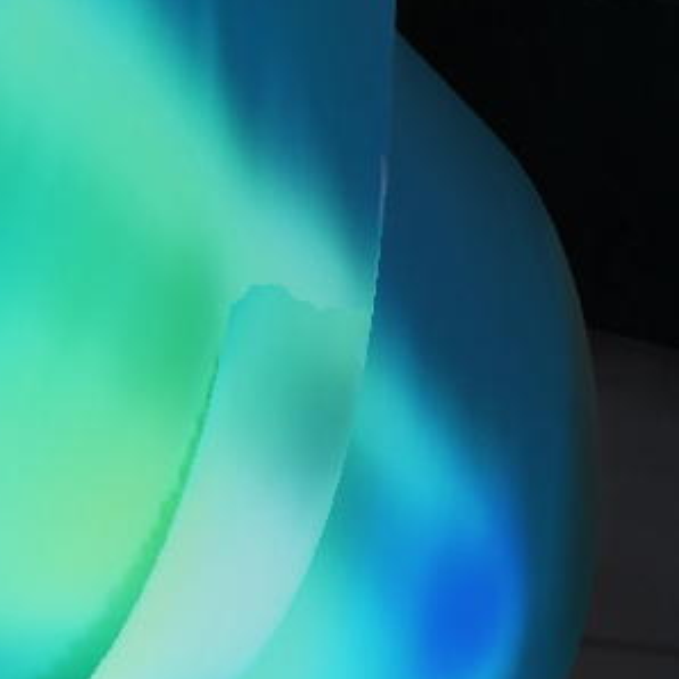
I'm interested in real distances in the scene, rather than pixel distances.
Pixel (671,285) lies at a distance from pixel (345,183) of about 1.143 meters.
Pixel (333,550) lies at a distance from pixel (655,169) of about 1.085 meters.
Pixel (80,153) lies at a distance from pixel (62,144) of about 0.004 meters.
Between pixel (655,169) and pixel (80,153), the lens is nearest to pixel (80,153).
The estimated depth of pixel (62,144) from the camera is 0.383 meters.
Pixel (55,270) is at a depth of 0.383 meters.
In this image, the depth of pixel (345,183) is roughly 0.451 meters.
